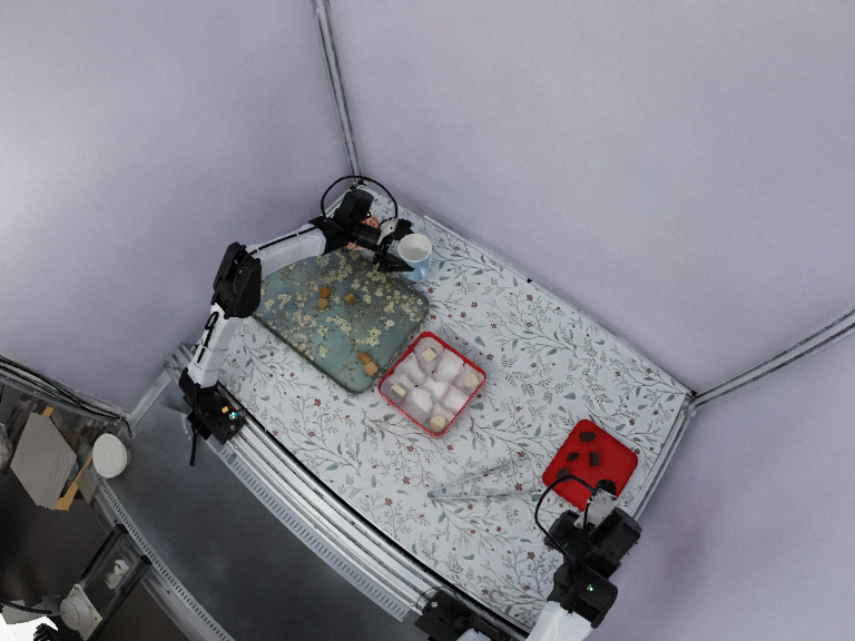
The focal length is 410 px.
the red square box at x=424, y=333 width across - 7.5 inches.
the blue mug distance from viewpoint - 41.1 inches.
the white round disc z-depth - 34.1 inches.
